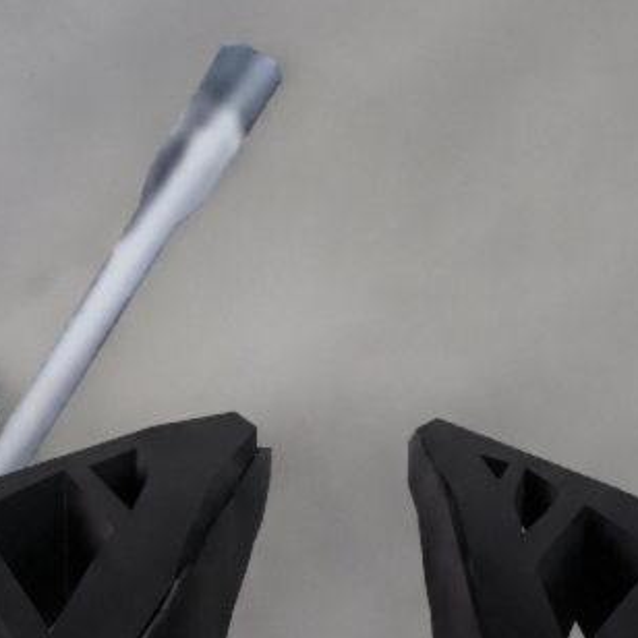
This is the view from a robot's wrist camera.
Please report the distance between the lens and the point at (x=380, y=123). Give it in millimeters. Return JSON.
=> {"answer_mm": 146}
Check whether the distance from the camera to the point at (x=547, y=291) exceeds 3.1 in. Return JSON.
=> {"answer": true}
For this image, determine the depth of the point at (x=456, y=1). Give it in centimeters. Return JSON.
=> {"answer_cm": 14}
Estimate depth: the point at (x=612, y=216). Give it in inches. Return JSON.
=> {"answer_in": 6}
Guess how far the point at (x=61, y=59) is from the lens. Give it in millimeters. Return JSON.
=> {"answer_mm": 145}
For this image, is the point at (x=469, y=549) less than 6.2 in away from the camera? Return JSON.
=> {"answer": true}
